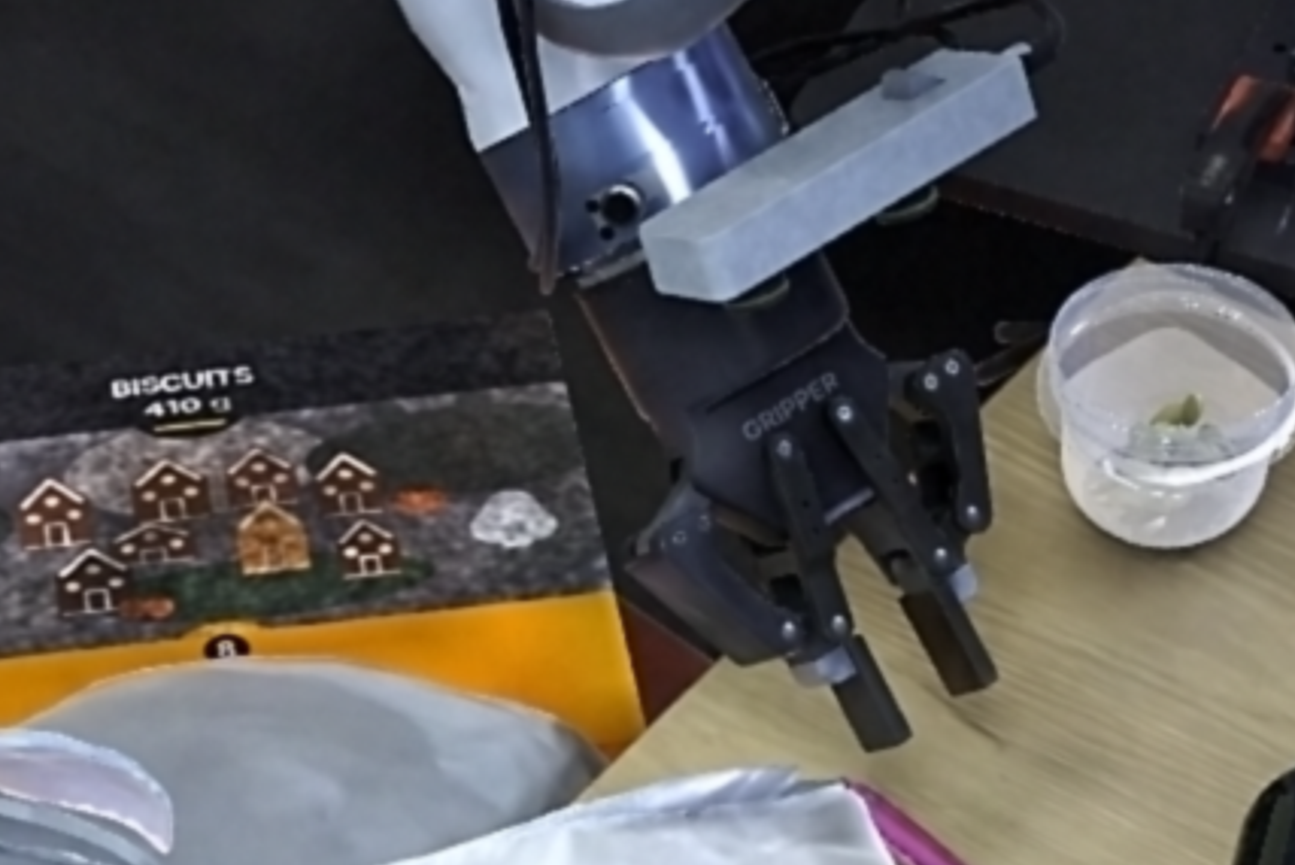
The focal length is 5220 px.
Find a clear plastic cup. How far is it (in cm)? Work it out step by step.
Position in the image: (1099, 353)
Endpoints: (1172, 264), (1172, 546)
Span in the image = 546 - 264 = 282 px
Physical span ≈ 9.9 cm
Distance from the camera = focal length · physical span / span in the image = 5220 · 9.9 / 282 = 183.3 cm
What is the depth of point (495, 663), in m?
1.980
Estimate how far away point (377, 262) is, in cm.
307.4
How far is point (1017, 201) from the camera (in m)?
1.973
